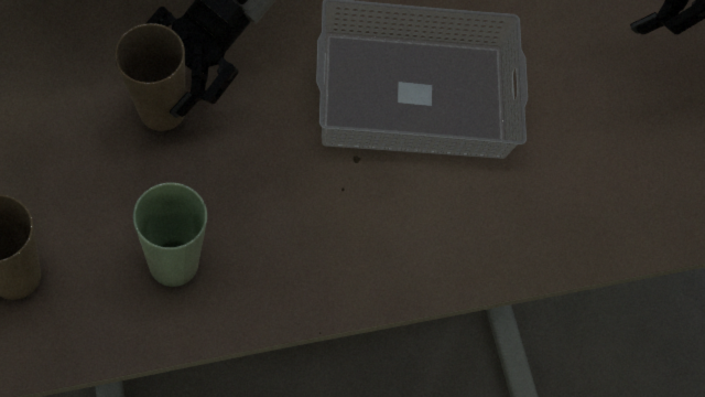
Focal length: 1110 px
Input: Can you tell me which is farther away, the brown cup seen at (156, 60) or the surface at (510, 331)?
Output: surface at (510, 331)
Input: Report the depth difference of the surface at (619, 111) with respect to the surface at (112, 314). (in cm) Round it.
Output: 22
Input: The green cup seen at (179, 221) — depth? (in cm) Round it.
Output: 143
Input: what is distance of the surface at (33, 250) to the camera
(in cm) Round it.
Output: 134
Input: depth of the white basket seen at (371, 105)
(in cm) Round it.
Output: 161
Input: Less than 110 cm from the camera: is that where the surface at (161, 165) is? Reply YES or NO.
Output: NO.
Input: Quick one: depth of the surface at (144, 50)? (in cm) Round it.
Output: 146
